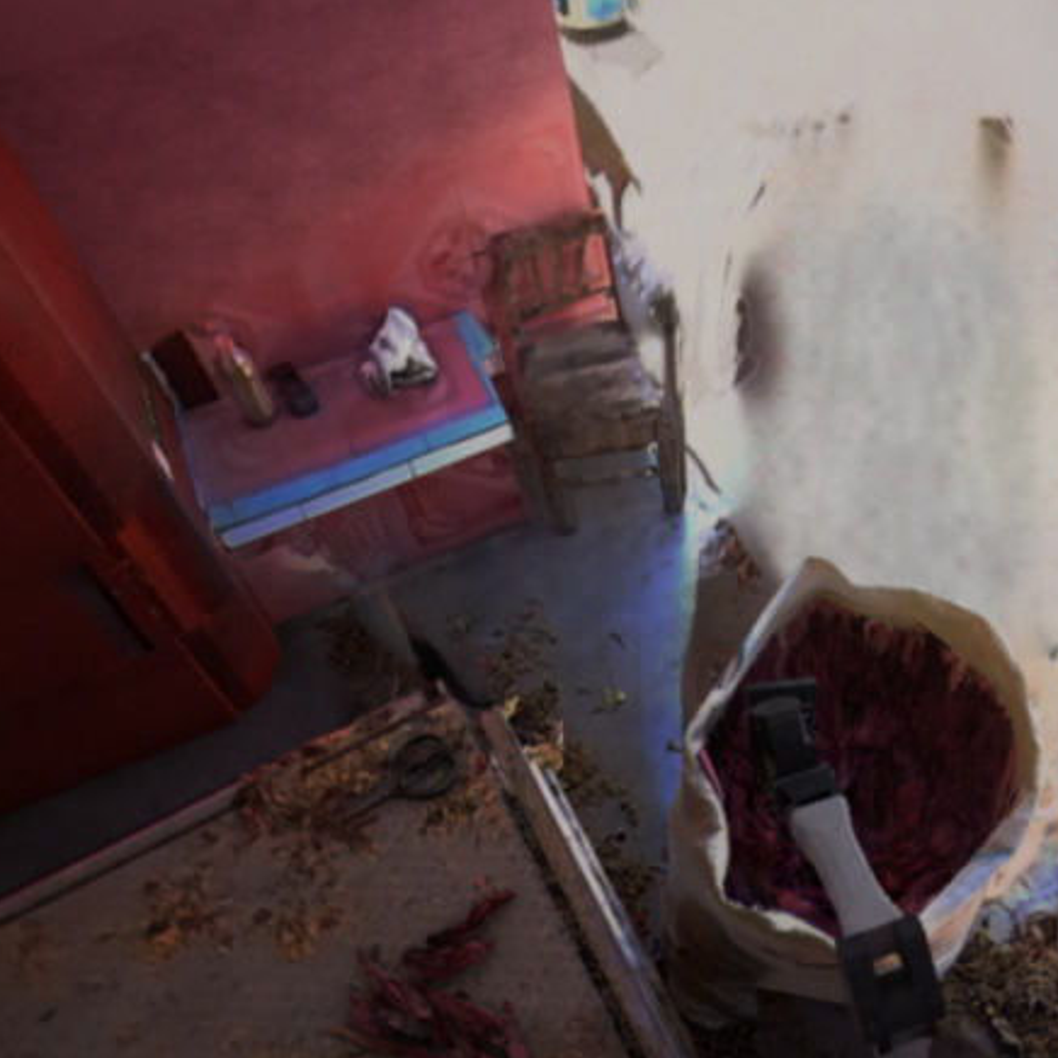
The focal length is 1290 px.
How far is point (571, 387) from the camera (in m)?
2.83
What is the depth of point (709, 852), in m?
1.72
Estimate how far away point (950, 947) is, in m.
2.03
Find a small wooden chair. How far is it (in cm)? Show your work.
Pixel: (615, 408)
Opposite edges: (536, 235), (613, 484)
Size in pixels = √((613 - 536)² + (484 - 235)²) = 261 px
Real size ≈ 55.9 cm
Distance = focal length · real size / size in pixels = 1290 · 55.9 / 261 = 276.3 cm
